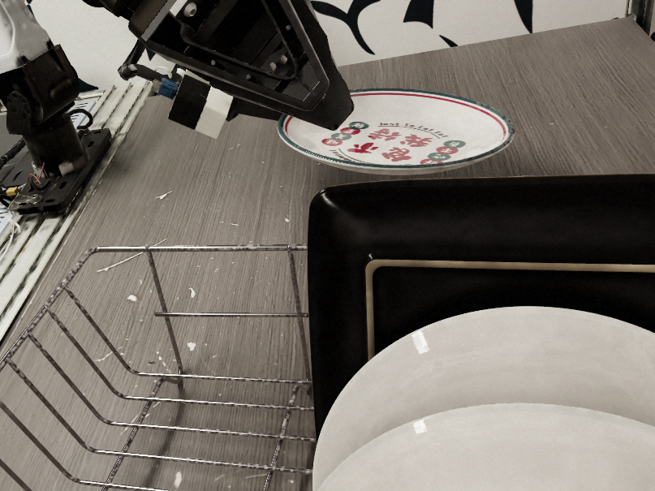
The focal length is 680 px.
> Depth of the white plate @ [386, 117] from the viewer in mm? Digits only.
671
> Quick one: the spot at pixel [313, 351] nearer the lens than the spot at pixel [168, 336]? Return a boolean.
true
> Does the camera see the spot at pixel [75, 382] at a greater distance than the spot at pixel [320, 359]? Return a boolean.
true
